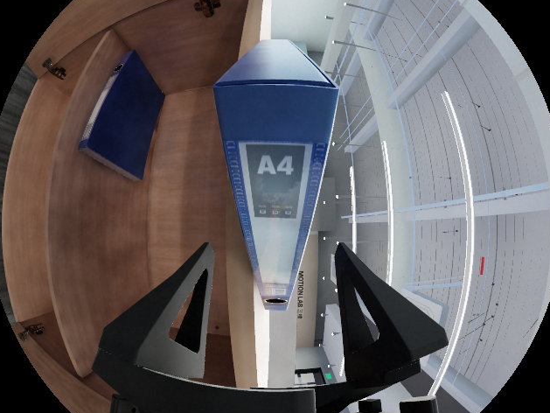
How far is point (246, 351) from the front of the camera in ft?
0.510

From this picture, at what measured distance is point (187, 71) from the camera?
515 mm

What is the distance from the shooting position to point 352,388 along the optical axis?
0.061m

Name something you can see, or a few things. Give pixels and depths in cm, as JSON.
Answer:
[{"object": "shelf board", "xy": [99, 211], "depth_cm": 35.6}, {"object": "blue folder", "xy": [275, 194], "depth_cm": 8.1}]

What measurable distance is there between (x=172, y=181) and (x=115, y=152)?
0.235 m

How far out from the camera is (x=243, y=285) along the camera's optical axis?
0.162 meters

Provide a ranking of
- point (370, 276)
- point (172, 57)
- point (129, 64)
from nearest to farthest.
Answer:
point (370, 276)
point (129, 64)
point (172, 57)

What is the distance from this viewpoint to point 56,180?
0.720ft

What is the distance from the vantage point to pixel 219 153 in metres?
0.600

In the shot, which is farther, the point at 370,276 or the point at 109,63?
the point at 109,63

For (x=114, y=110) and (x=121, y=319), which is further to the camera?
(x=114, y=110)

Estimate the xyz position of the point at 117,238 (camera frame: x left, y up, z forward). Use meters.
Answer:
(0.430, -0.087, 0.423)

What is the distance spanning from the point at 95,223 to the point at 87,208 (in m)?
0.046

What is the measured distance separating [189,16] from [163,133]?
1.367 feet

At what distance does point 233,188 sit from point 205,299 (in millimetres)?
64

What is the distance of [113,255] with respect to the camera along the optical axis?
0.398 metres

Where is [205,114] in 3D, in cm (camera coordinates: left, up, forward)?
(24.3, 32.0, 61.4)

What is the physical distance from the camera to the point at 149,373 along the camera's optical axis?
0.034 metres
